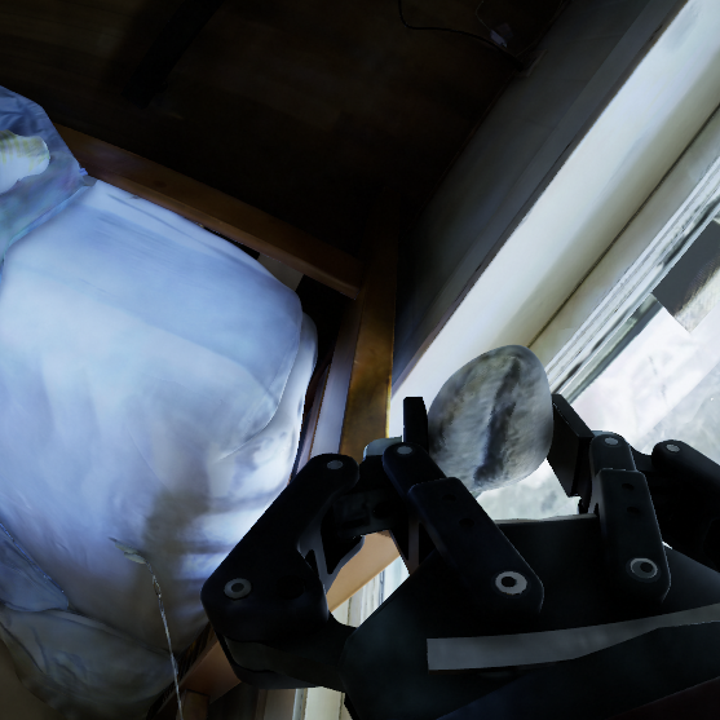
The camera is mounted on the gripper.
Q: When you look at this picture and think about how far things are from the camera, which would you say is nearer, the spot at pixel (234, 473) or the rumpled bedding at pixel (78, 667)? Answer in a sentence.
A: Between the spot at pixel (234, 473) and the rumpled bedding at pixel (78, 667), the one that comes first in depth is the spot at pixel (234, 473).
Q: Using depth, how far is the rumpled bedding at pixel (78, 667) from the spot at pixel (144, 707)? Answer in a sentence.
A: A string stretched from the rumpled bedding at pixel (78, 667) to the spot at pixel (144, 707) would measure 0.191 m.
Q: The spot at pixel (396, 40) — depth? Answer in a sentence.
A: From where the picture was taken, the spot at pixel (396, 40) is about 0.824 m away.
